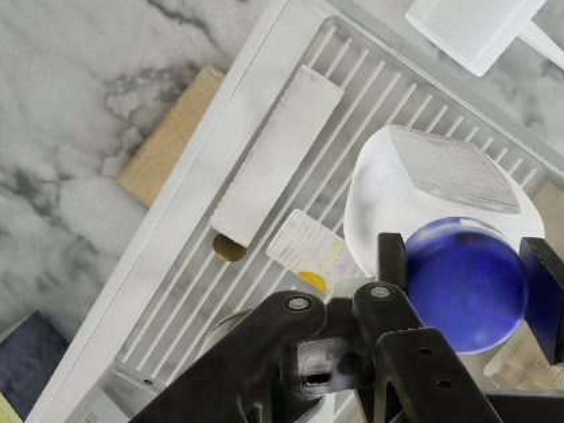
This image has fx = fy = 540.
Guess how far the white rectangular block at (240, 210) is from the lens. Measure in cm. 27.7 centimeters
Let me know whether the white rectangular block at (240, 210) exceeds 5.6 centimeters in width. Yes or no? no
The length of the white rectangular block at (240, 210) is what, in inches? 3.7 inches
